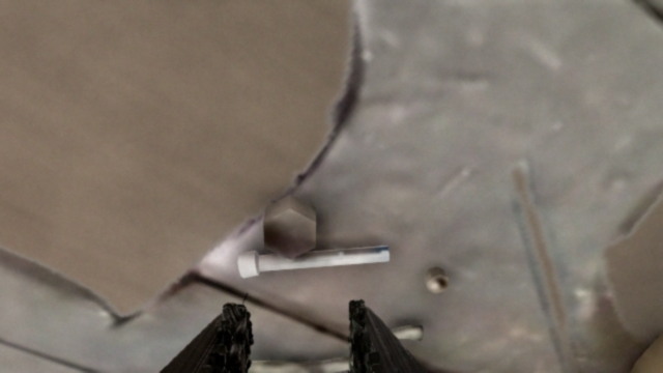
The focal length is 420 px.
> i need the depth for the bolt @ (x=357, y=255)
~0.138 meters
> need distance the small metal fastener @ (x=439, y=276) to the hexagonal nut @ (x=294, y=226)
~0.053 meters
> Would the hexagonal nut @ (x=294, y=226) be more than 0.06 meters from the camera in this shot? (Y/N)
Y
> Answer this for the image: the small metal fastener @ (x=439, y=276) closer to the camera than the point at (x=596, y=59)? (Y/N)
N
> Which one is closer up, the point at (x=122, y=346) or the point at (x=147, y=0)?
the point at (x=147, y=0)
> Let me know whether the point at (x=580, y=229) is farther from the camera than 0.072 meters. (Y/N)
Y
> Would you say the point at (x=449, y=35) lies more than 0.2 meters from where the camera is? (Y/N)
N
